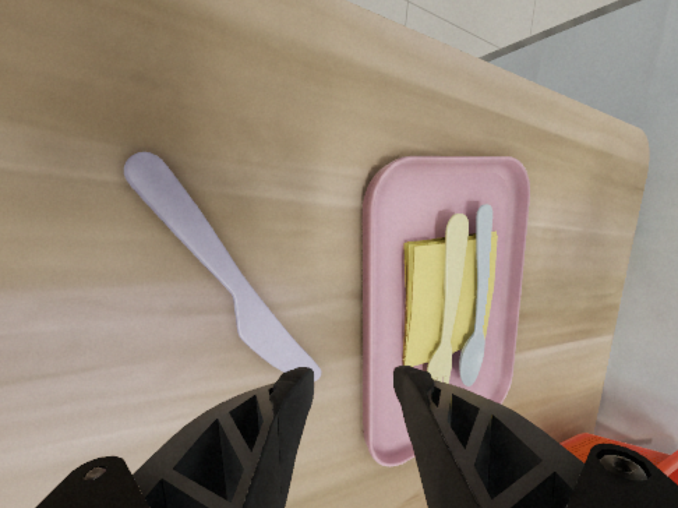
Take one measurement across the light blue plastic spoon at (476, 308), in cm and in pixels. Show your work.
Actual span ≈ 16.0 cm
Endpoints: (468, 386), (489, 205)
Apparent span = sqrt((489 - 468)^2 + (386 - 205)^2) = 182 px
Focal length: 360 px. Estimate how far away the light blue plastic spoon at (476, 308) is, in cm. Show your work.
Depth = focal length * actual span / apparent span = 360 * 16.0 / 182 = 31.6 cm
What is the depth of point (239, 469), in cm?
6.4
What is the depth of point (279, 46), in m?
0.202
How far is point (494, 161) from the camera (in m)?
0.289
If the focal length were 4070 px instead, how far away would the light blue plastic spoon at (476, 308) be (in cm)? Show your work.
Depth = focal length * actual span / apparent span = 4070 * 16.0 / 182 = 357.8 cm
